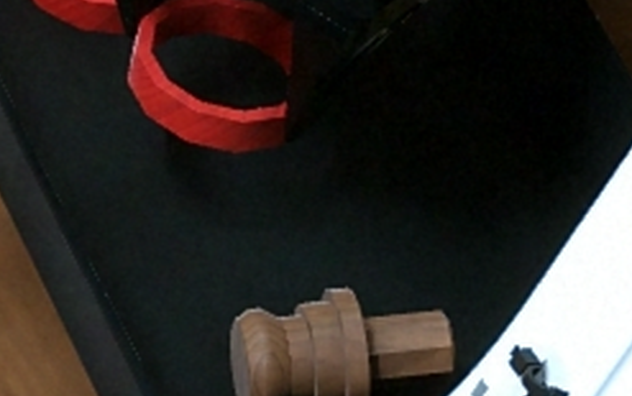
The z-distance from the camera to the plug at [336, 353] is 1.32 m.
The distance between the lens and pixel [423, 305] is 1.39 m.
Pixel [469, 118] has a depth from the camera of 1.44 m.
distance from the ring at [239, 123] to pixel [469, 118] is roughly 0.11 m
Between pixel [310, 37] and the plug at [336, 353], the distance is 0.09 m.
